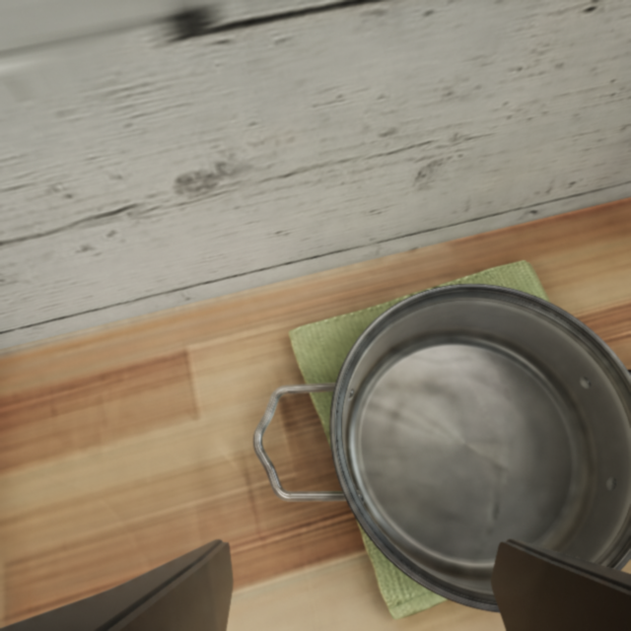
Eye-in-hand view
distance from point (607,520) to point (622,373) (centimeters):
4.5
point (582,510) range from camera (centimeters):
17.1
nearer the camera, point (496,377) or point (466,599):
point (466,599)
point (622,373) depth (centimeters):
16.2
